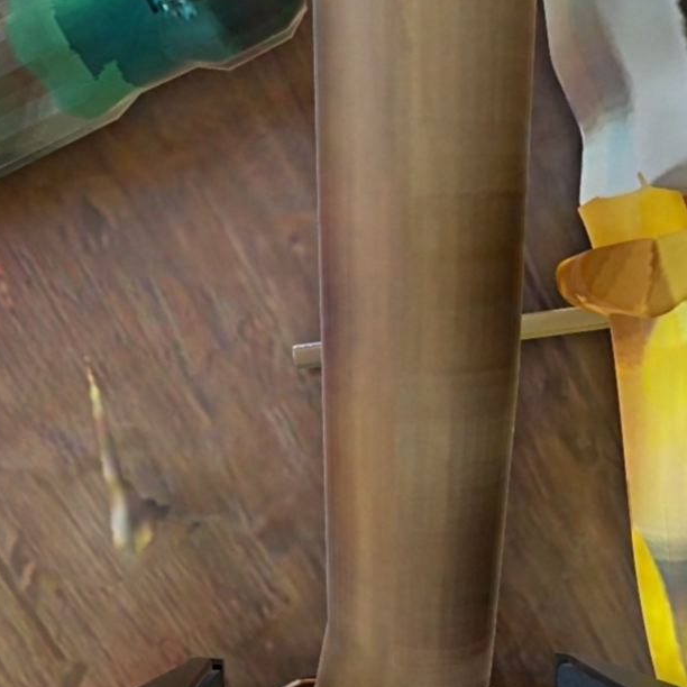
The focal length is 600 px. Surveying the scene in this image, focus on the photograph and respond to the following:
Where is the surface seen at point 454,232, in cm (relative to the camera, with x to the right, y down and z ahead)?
(1.2, -1.2, 6.8)

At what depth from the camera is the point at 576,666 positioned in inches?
3.23

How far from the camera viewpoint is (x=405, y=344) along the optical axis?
7.1cm

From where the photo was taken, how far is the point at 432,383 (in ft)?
0.236

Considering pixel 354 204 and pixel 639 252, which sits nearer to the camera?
pixel 354 204

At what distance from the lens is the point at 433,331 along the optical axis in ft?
0.232

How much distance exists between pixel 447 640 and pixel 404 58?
7.3cm

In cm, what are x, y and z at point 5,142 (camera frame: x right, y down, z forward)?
(-5.1, -3.0, 9.5)

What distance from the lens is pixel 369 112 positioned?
2.66 inches

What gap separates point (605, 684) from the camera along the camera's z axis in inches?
2.87

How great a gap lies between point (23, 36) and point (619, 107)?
3.38 inches

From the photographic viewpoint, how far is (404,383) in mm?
72

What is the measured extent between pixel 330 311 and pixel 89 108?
0.167 feet

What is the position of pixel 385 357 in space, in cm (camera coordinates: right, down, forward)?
(0.5, 0.2, 7.2)

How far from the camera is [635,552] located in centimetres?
10.1

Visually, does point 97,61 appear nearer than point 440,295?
No

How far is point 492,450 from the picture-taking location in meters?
0.076

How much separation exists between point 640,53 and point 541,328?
0.044 metres

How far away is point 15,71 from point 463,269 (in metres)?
0.069
